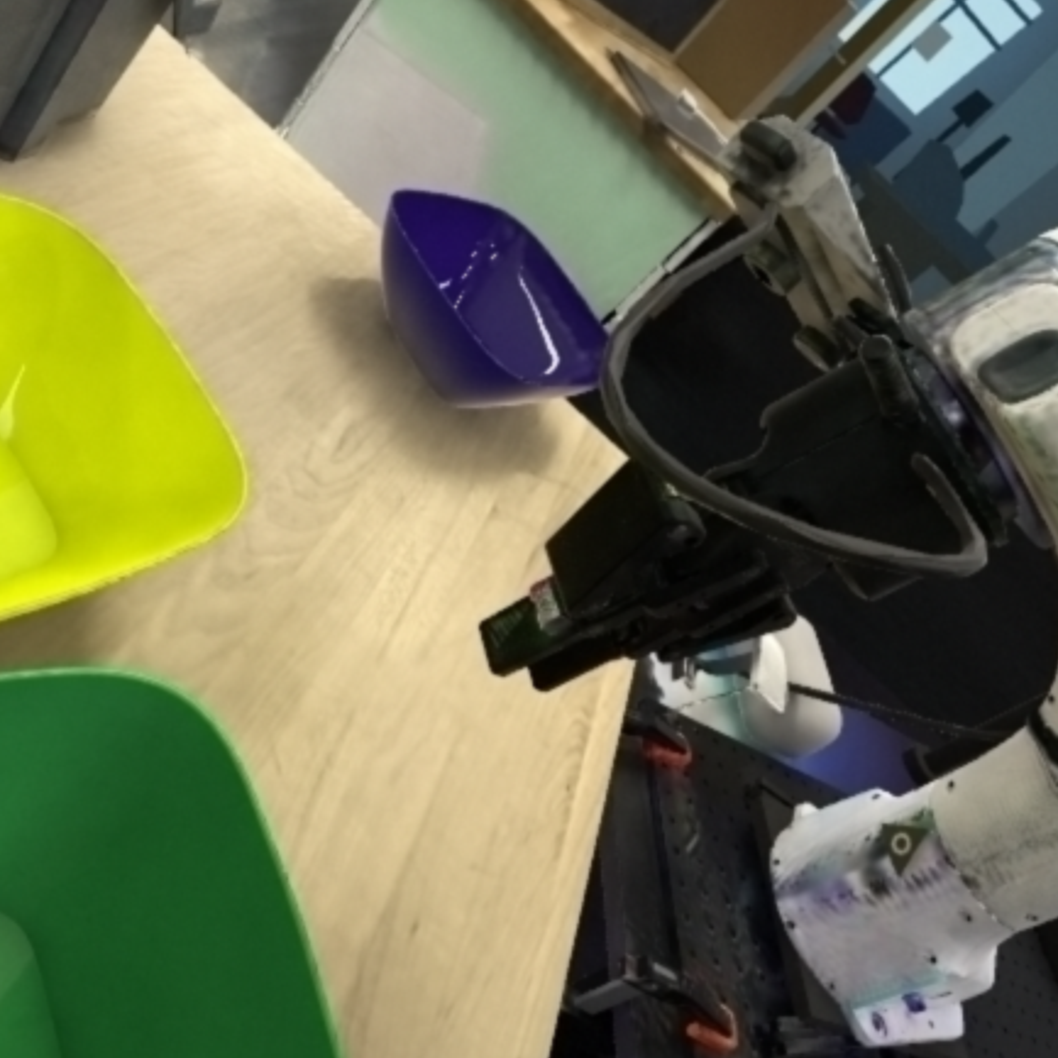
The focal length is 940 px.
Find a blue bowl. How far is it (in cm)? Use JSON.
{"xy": [494, 277], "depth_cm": 82.9}
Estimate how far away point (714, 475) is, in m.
0.30
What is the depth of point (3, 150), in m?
0.56
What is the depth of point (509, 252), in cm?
82.8
